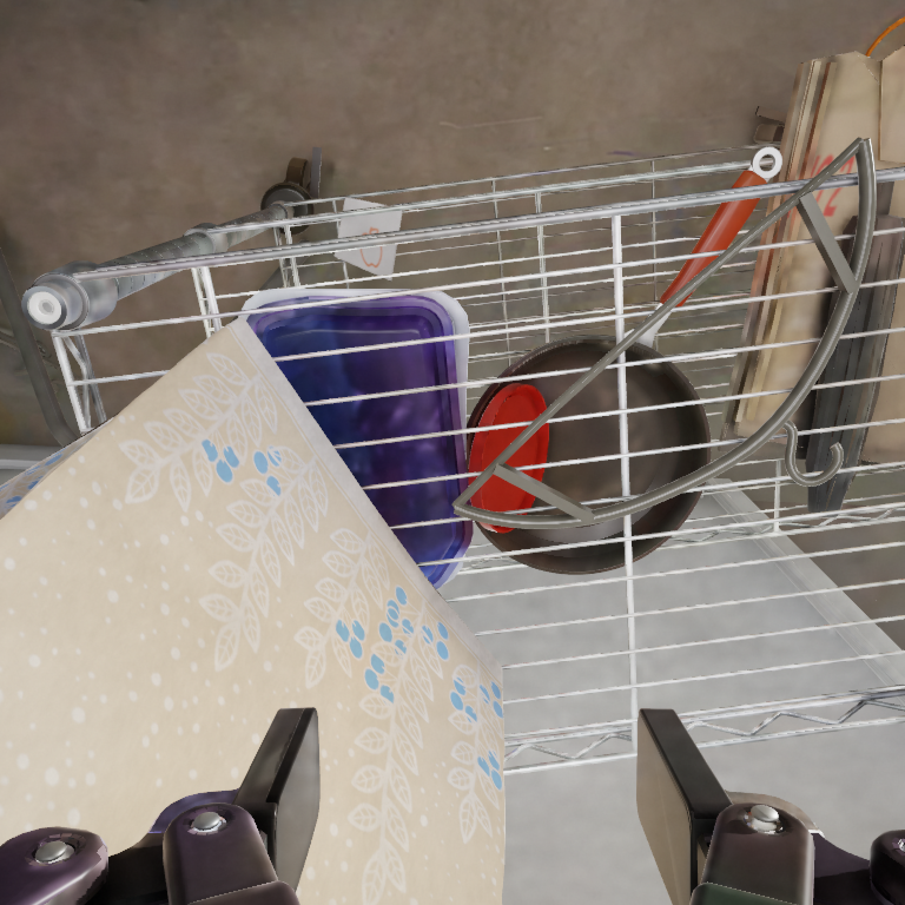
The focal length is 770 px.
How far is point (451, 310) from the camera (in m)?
0.646
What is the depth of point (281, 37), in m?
1.271
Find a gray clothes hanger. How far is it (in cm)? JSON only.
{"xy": [843, 309], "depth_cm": 45.1}
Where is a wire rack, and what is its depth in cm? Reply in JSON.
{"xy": [51, 301], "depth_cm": 42.2}
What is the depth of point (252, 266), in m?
1.398
